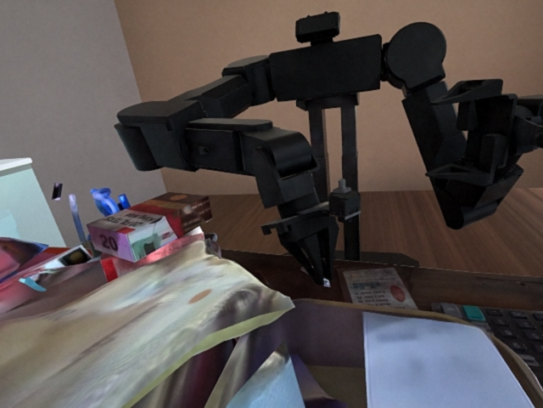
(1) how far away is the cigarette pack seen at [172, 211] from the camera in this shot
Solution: 25.0cm, roughly.
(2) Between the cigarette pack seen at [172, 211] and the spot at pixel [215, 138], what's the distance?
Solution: Close to 21.9cm.
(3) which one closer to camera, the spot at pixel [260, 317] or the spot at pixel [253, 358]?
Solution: The closer one is the spot at pixel [260, 317].
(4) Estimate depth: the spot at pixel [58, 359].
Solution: That's 14.8cm.
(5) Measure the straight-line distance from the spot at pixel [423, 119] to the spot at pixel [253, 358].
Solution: Somewhere around 65.1cm.
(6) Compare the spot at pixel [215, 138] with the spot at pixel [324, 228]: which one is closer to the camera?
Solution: That's the spot at pixel [324, 228].
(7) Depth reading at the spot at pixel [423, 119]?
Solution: It's roughly 65.9cm from the lens.
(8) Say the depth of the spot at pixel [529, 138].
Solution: Looks like 38.1cm.
